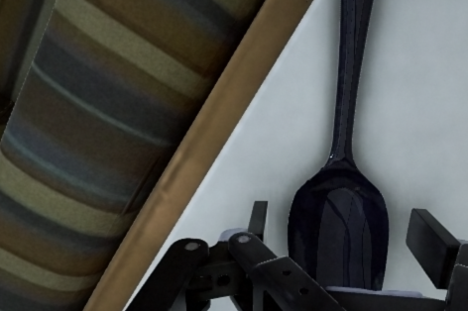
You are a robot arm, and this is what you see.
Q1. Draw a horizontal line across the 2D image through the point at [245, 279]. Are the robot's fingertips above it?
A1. Yes.

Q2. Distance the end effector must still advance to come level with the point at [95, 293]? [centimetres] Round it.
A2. Approximately 4 centimetres.

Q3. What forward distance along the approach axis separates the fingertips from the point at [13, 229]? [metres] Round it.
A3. Looks like 0.05 metres.

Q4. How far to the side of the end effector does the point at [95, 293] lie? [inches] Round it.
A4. That's 7 inches to the left.

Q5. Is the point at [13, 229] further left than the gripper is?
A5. yes

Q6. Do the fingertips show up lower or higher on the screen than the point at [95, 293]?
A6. The fingertips are higher in the picture.

